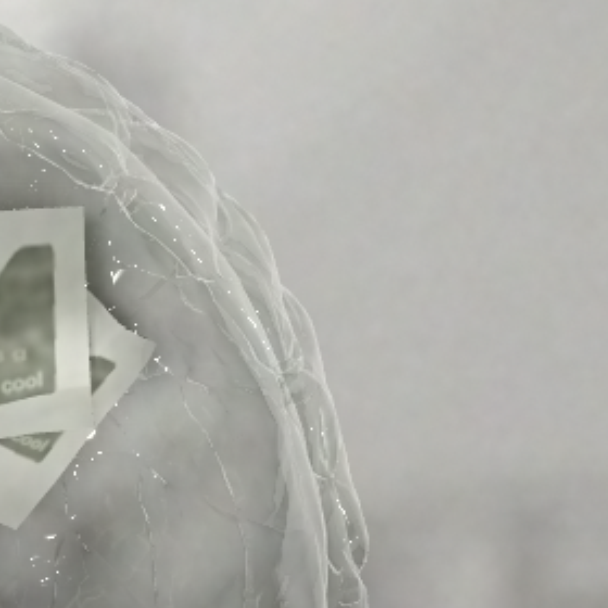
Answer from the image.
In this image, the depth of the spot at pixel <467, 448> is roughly 186 mm.
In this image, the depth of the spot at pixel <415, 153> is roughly 163 mm.
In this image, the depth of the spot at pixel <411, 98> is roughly 159 mm.
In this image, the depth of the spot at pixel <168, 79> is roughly 157 mm.
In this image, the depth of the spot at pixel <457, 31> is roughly 155 mm.
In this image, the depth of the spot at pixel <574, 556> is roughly 197 mm.
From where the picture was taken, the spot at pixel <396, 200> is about 166 mm away.
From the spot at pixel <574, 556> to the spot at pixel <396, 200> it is 70 mm.
